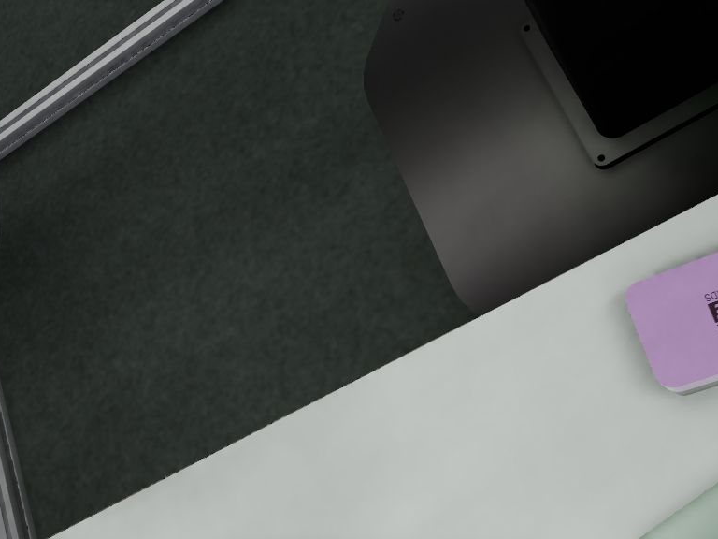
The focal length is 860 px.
distance from camera to the surface at 411,343, in centimetres?
Answer:
Approximately 114 centimetres
If you measured from the camera, would the whiteboard eraser near 694,312 or the surface at 307,169 be closer?
Answer:
The whiteboard eraser near 694,312
Check: the surface at 7,29 nearer than 300 centimetres to camera? Yes or no?
Answer:
Yes
If I'm looking through this camera, how far away is the surface at 518,522, in centimetres?
Answer:
Approximately 41 centimetres
Along the viewing direction, how far away is the surface at 633,367, in centimetres?
Answer:
Approximately 40 centimetres
